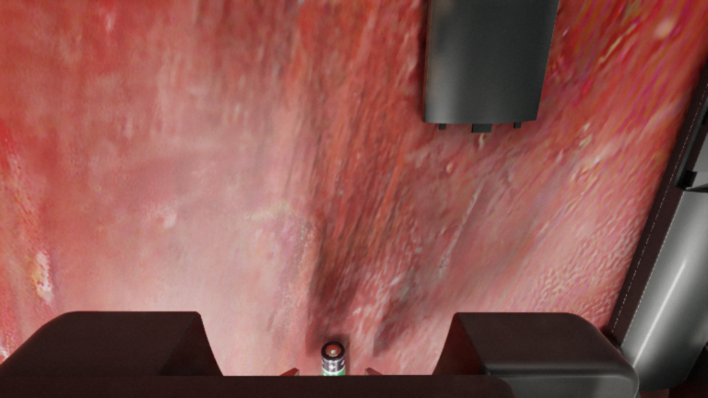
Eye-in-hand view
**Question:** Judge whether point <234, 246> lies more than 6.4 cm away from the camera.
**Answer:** yes

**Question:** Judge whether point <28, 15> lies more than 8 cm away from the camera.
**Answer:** yes

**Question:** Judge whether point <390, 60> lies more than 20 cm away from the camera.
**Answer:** no

